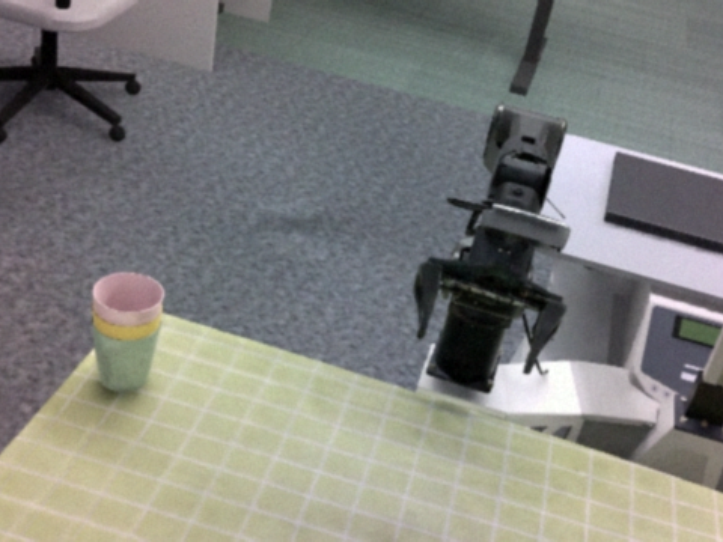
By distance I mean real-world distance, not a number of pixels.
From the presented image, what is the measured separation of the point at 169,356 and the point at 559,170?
76.3cm

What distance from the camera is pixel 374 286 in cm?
281.4

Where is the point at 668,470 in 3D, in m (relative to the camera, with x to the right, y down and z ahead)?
(0.394, 0.256, 1.361)

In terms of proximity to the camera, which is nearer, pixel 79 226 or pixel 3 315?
pixel 3 315

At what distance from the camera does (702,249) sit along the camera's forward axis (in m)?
1.565

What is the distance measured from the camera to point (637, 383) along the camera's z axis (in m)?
1.403

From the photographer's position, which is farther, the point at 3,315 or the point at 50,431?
the point at 3,315

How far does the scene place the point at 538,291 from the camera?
107.3 cm

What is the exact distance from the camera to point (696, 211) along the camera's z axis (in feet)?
5.325

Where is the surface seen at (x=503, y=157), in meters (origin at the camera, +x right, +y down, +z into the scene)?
(0.162, -0.130, 1.203)

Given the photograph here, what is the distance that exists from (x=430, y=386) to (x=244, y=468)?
0.271 m

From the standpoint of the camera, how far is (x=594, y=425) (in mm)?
1414

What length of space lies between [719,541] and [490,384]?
0.983 ft

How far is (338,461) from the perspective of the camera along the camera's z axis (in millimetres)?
1146

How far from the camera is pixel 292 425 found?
1181 millimetres

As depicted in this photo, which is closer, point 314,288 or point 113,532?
point 113,532

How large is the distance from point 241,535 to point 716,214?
3.126 ft
